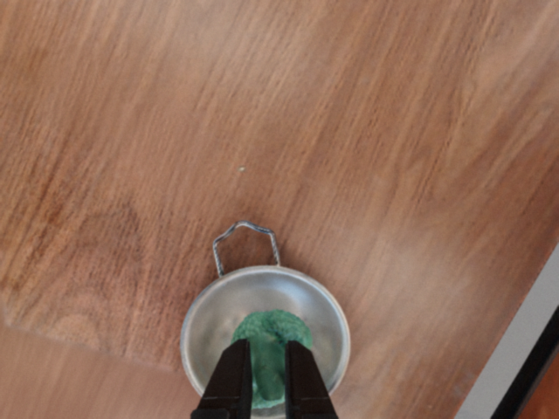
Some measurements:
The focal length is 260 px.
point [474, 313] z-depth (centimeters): 18
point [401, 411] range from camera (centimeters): 19
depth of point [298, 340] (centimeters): 14
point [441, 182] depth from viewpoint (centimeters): 17
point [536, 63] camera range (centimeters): 16
